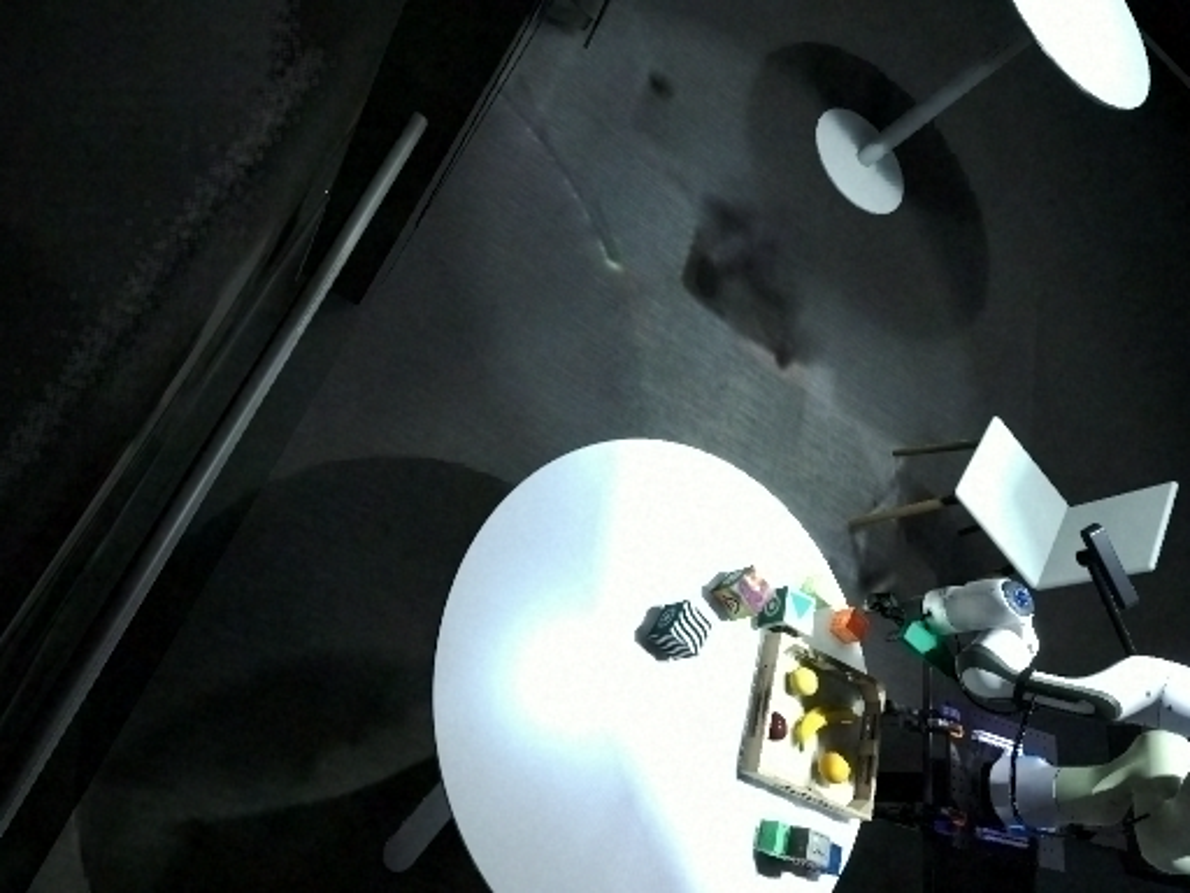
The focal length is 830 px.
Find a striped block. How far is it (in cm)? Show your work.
Position in the image: (675, 638)
Endpoints: (660, 611), (701, 648)
Span in the image = sqrt((701 - 660)**2 + (648 - 611)**2) = 55 px
Actual span ~ 10.6 cm
Depth = focal length * actual span / span in the image = 830 * 10.6 / 55 = 160.0 cm
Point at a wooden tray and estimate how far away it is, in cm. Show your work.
Position in the image: (777, 663)
Endpoints: (804, 799), (830, 656)
Span in the image = sqrt((830 - 804)**2 + (799 - 656)**2) = 145 px
Actual span ~ 28.7 cm
Depth = focal length * actual span / span in the image = 830 * 28.7 / 145 = 164.3 cm
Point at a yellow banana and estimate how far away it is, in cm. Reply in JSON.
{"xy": [823, 712], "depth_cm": 169.0}
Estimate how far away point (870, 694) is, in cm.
178.2
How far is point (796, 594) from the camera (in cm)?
169.7
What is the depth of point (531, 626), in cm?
147.5
